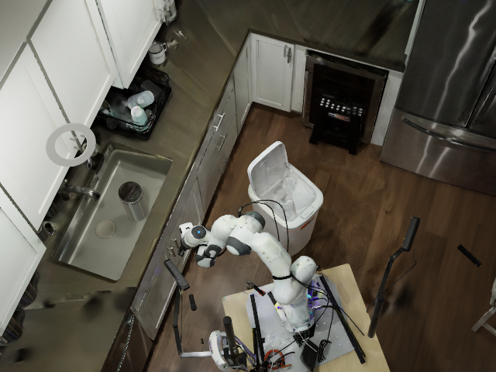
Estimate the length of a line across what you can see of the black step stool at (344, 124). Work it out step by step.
Physical span ≈ 29.5 cm
Edge pixels: (316, 117), (361, 129)
Span in the image = √((361 − 316)² + (129 − 117)²) = 47 px
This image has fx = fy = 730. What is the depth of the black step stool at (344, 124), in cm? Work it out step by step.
Distance = focal length × physical span ÷ span in the image = 730 × 29.5 ÷ 47 = 458.2 cm
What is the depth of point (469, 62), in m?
3.63
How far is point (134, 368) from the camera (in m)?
3.99
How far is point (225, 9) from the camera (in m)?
4.27
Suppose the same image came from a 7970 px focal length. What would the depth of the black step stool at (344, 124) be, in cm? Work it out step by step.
Distance = focal length × physical span ÷ span in the image = 7970 × 29.5 ÷ 47 = 5002.4 cm
